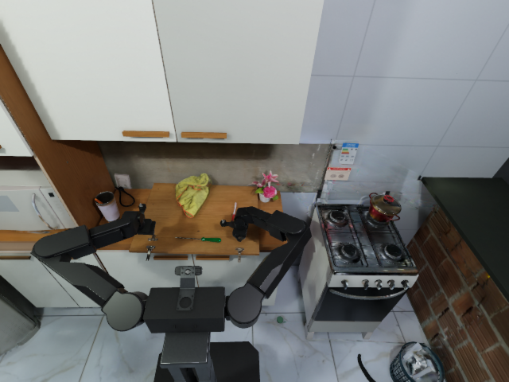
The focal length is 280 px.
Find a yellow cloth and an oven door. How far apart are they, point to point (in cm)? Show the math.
Yellow cloth: pixel (201, 185), depth ≈ 166.4 cm
Oven door: pixel (345, 299), depth ≈ 160.8 cm
Offset across the image ≈ 108.2 cm
Depth offset = 166.4 - 160.8 = 5.6 cm
Total distance = √(offset across the image² + depth offset²) = √(108.2² + 5.6²) = 108.3 cm
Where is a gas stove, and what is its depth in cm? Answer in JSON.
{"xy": [312, 270], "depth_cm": 185.8}
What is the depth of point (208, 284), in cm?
175.5
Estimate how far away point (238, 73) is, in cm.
98.4
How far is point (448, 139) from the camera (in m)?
1.578
